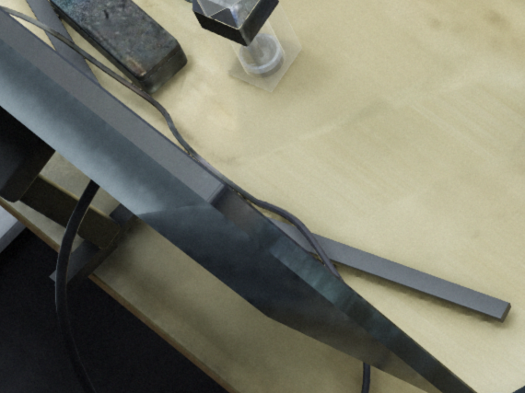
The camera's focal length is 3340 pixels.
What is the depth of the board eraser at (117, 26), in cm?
272.8
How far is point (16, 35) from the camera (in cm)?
208.2
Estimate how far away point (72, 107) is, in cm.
207.0
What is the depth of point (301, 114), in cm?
258.2
